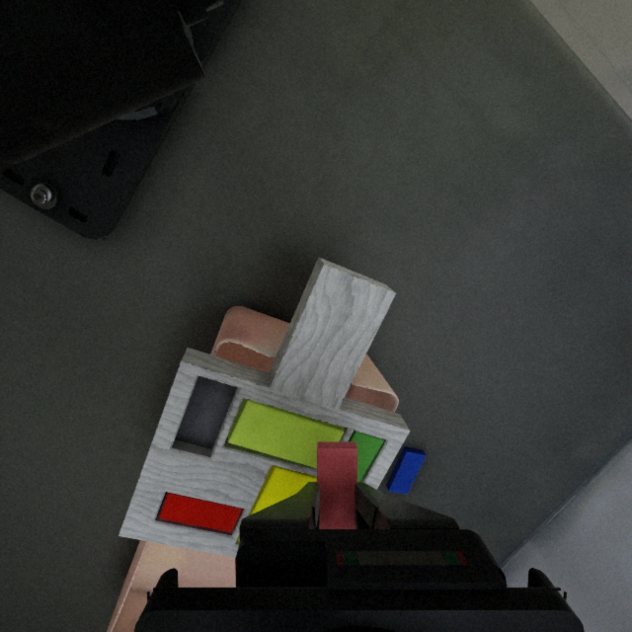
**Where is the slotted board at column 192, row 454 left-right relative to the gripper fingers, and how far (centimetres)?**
Maybe 7.6 cm left.

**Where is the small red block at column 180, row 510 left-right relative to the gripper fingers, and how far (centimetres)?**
Maybe 8.7 cm left.

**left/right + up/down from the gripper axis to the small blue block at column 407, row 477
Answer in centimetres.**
Go 6.9 cm right and 6.7 cm down.

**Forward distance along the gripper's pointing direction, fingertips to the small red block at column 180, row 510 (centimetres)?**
The small red block at column 180, row 510 is 2.8 cm ahead.

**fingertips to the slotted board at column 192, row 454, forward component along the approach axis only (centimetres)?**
Estimated 1.9 cm.

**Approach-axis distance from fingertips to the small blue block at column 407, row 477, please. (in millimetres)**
About 139 mm, forward only.

